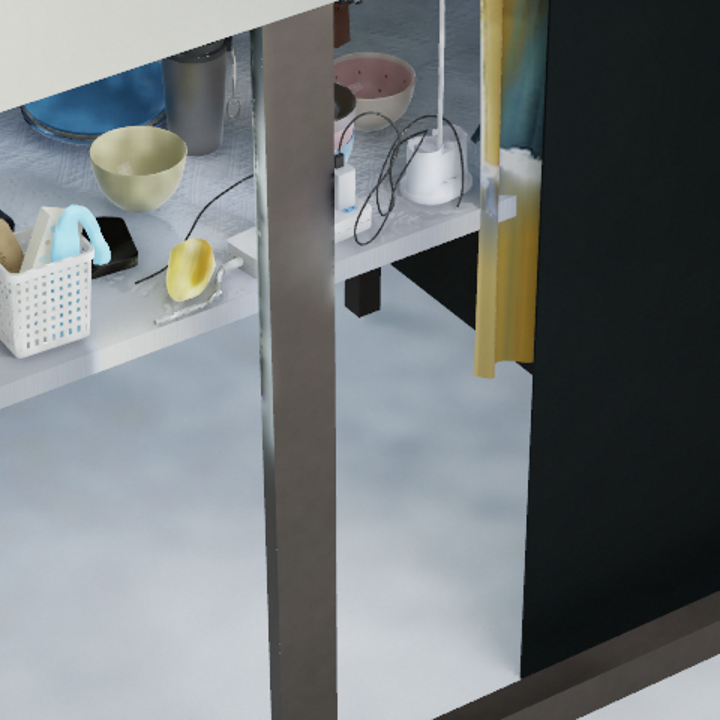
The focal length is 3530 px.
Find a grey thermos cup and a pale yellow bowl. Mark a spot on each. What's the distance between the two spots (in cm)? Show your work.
Grey thermos cup: at (192, 95), depth ~ 434.2 cm
Pale yellow bowl: at (135, 155), depth ~ 434.3 cm
Gap in the image plane ~ 10.2 cm
Depth gap = 434.3 - 434.2 = 0.1 cm
Total distance = sqrt(gap in the image plane**2 + depth gap**2) = sqrt(10.2**2 + 0.1**2) = 10.2 cm
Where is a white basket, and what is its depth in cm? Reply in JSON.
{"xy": [23, 338], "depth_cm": 402.2}
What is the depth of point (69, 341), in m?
4.06
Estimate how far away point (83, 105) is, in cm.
447.4
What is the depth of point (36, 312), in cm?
404.9
